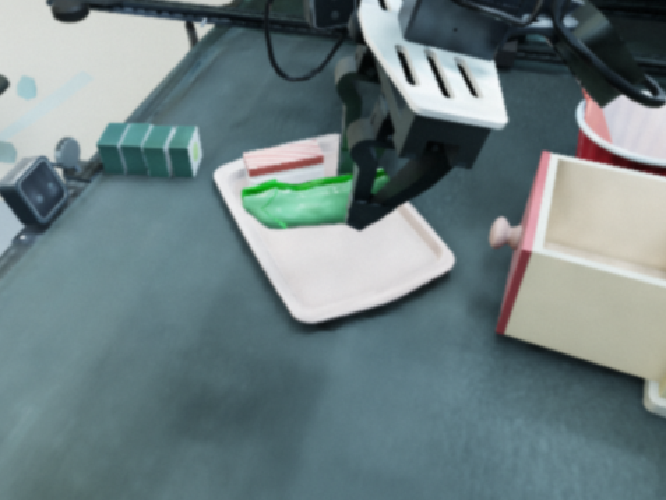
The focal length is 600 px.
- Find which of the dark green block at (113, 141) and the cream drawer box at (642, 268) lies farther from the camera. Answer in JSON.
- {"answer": "dark green block"}
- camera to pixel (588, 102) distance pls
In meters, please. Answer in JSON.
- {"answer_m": 0.482}
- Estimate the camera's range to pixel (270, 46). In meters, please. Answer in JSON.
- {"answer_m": 0.559}
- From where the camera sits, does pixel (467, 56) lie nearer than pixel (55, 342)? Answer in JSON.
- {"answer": true}
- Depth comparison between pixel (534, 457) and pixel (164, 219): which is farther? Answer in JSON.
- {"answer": "pixel (164, 219)"}
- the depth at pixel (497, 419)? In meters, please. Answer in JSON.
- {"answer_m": 0.412}
